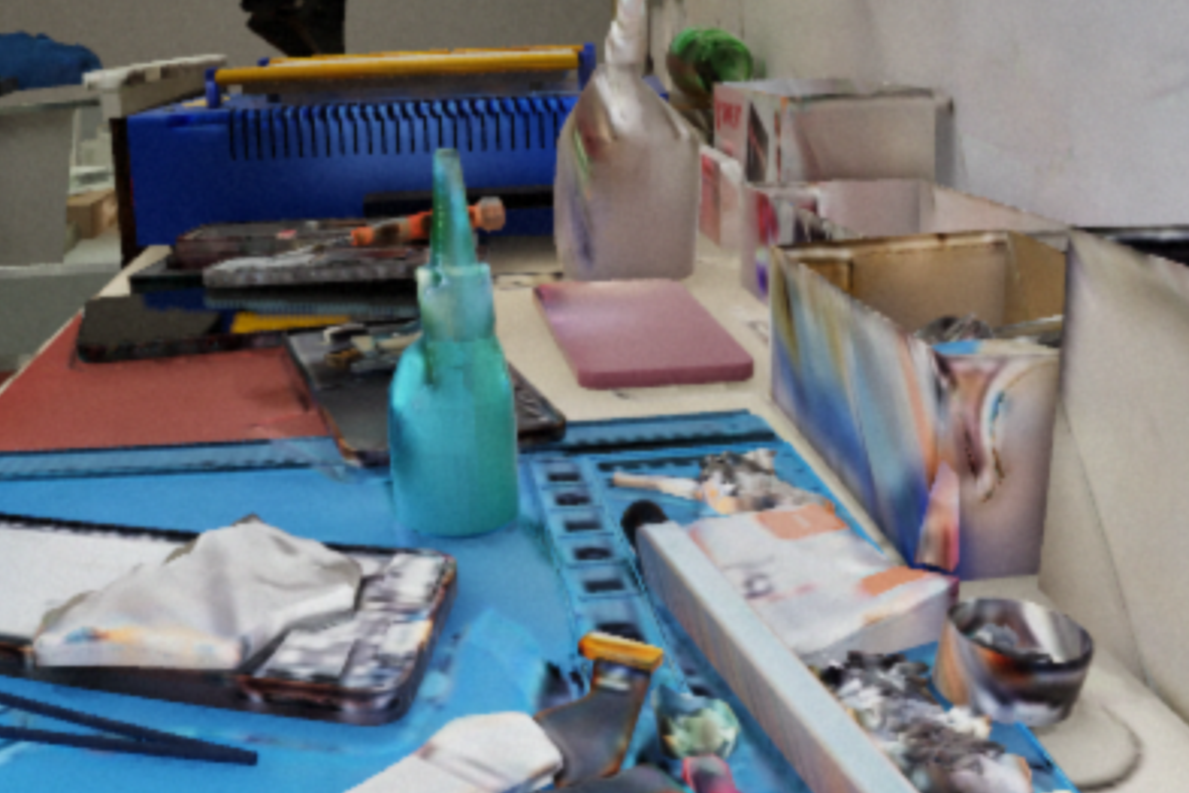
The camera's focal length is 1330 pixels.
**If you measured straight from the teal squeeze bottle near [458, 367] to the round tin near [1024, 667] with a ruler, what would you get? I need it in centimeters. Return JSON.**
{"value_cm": 16.7}

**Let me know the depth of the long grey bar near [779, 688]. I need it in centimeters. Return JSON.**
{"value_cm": 24.1}

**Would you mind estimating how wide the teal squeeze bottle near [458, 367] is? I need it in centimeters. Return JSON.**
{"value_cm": 3.4}

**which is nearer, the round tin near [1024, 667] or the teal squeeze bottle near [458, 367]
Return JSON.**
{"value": "round tin"}

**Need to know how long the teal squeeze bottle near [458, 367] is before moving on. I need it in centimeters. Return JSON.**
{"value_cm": 7.5}

